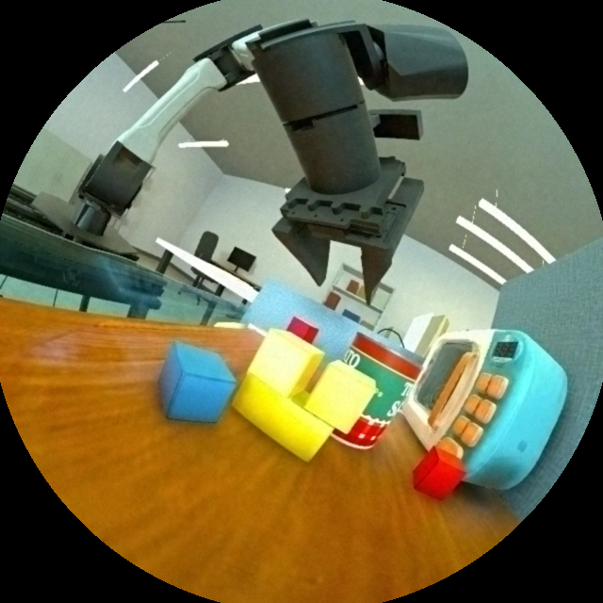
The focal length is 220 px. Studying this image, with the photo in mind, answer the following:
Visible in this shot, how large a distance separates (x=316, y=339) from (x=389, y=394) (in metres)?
0.379

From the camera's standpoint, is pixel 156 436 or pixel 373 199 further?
pixel 373 199

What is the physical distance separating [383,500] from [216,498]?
9.5cm

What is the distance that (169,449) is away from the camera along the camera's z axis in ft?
0.198

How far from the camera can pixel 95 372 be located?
66 mm

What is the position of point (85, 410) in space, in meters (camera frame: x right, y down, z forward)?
(-0.084, 0.042, 0.045)

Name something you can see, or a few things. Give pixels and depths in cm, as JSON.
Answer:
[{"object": "yellow block", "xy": [309, 436], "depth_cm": 10.1}, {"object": "blue block", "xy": [192, 392], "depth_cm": 8.1}, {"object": "red block", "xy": [439, 474], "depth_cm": 9.2}]

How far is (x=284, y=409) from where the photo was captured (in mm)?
109

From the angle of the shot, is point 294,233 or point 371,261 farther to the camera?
point 294,233

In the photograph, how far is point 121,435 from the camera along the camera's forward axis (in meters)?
0.050

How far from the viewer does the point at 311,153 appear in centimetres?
10.9

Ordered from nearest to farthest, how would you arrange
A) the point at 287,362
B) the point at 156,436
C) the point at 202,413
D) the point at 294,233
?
the point at 156,436 < the point at 202,413 < the point at 287,362 < the point at 294,233

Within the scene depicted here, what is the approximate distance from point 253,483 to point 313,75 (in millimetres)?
192

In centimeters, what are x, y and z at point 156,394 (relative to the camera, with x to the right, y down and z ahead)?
(-7.5, 4.8, 8.7)

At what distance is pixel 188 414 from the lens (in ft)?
0.273

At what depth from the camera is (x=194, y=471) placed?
0.058m

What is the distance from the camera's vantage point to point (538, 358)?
0.092m
